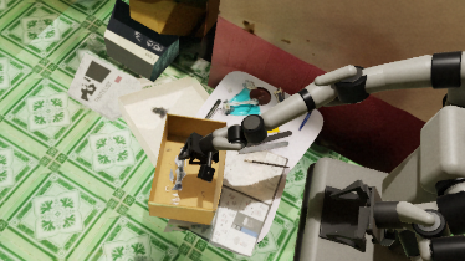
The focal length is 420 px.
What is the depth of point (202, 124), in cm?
136.4
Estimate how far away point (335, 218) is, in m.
1.479
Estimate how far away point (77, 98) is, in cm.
180.5
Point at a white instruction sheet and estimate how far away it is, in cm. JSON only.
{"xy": [244, 189], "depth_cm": 137.2}
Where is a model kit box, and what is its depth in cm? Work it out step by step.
Location: (148, 55)
Opposite edges: (108, 23), (170, 63)
Size in pixels = √((170 − 108)² + (63 − 23)²) = 74 px
Real size ≈ 31.1 cm
Distance = focal length × real size ÷ size in pixels = 420 × 31.1 ÷ 74 = 176.5 cm
